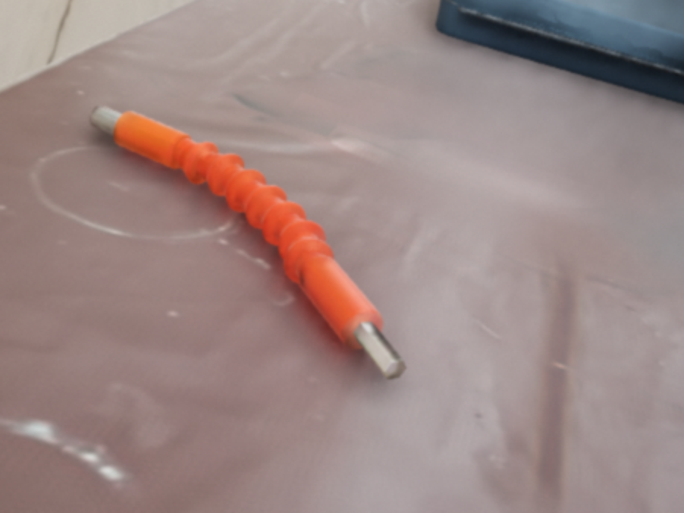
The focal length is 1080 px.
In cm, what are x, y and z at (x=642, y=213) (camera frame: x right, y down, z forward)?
(14.6, -2.1, 52.7)

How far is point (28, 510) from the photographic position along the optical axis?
0.792 ft

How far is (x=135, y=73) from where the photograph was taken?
0.521 meters

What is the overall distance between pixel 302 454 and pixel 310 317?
7.3 centimetres

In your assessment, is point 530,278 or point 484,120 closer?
point 530,278

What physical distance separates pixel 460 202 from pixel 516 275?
6.5 centimetres

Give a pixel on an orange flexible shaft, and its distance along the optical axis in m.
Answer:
(335,302), 0.337 m

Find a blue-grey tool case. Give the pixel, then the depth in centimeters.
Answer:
[589,9], 72.7 centimeters

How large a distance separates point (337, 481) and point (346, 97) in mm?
325

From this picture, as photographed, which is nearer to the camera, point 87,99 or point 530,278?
point 530,278

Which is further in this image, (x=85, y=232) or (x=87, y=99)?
(x=87, y=99)

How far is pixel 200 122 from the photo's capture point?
485 millimetres

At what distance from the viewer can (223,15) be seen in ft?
2.154

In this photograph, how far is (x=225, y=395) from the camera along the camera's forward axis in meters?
0.301

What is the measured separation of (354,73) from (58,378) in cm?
36.6

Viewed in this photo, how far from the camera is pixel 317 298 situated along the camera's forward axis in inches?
13.57

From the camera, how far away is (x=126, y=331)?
1.038 ft

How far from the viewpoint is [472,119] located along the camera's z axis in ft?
1.954

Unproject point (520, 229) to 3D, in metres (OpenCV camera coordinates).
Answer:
(0.077, -0.012, 0.467)
